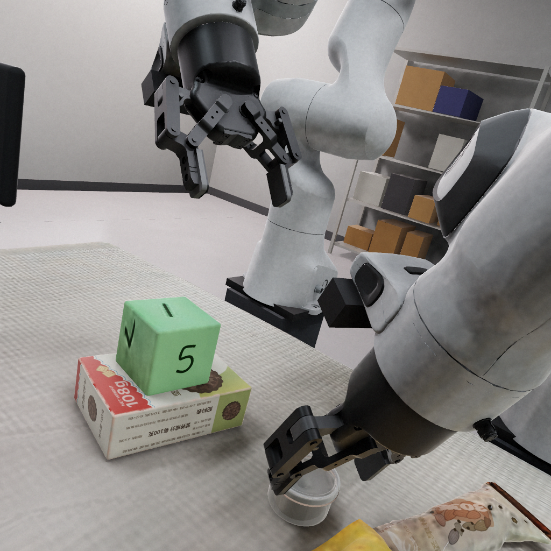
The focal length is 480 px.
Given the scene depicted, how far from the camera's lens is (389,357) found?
0.286 metres

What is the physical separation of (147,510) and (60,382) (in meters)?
0.199

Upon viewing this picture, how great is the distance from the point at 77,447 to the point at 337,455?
24.7 centimetres

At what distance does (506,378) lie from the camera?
0.810 feet

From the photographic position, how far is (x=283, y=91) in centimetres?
81.7

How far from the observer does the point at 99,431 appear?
1.455 feet

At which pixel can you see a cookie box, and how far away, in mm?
[119, 433], 428 mm

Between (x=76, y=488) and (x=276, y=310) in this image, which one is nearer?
(x=76, y=488)

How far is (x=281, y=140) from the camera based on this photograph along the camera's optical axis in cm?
49.2

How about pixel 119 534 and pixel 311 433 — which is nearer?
pixel 311 433

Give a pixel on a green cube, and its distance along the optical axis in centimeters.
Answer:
(186, 348), 46.2 centimeters

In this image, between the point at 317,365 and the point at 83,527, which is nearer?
the point at 83,527

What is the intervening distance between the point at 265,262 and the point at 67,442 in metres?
0.492

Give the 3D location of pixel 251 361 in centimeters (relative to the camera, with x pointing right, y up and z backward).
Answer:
(-3.4, -11.9, -67.0)

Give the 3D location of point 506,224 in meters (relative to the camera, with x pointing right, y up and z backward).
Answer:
(0.106, 0.024, -0.224)

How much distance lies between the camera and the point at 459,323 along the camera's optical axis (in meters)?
0.248

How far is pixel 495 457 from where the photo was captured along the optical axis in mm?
591

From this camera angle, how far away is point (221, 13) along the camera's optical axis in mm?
438

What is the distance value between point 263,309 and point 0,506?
548 millimetres
